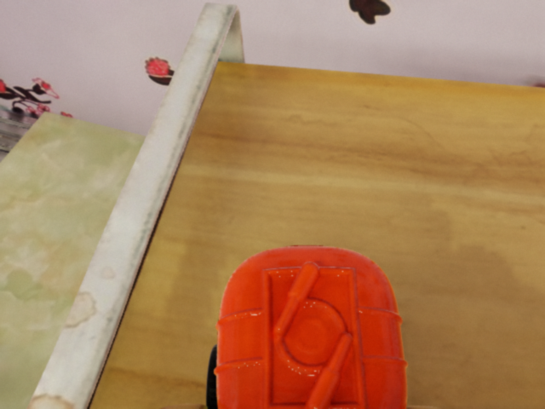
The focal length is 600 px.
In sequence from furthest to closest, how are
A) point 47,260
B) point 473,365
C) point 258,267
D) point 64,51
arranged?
1. point 64,51
2. point 47,260
3. point 473,365
4. point 258,267

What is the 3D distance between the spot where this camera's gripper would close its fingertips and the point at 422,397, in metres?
0.061

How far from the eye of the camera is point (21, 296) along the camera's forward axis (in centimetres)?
55.3

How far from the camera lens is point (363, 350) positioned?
0.248 ft

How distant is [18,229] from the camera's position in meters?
0.603

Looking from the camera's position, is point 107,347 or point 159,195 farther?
point 159,195

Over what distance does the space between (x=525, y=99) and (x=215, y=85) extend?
11.0 cm

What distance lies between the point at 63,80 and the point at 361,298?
25.48 inches

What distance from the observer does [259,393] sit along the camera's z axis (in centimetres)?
7.4

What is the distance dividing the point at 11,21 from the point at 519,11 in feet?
1.608

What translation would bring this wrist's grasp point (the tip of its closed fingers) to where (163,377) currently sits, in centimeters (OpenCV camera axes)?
(-3.2, 0.7, 5.6)

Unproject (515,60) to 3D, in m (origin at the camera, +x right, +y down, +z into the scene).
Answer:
(0.184, -0.109, 0.452)

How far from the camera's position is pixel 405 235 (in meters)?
0.173

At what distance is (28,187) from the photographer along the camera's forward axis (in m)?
0.639

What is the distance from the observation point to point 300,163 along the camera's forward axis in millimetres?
193

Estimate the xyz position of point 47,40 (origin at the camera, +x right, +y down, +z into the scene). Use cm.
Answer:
(-23.5, -17.1, 62.1)

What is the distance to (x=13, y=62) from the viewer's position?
2.193 feet

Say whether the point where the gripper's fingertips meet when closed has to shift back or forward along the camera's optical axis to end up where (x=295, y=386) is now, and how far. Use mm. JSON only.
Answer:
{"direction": "back", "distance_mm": 18}

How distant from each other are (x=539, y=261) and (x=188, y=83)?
0.114 meters

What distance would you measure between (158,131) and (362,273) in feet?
0.339

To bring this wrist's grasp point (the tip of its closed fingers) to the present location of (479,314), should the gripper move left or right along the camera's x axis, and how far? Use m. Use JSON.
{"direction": "right", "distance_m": 0.049}

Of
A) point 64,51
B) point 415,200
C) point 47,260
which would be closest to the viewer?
point 415,200

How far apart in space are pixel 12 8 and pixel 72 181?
185 millimetres

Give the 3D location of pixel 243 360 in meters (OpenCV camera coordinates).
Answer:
(-0.004, 0.020, 0.075)

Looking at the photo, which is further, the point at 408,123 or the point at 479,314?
the point at 408,123

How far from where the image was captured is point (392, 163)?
191 millimetres
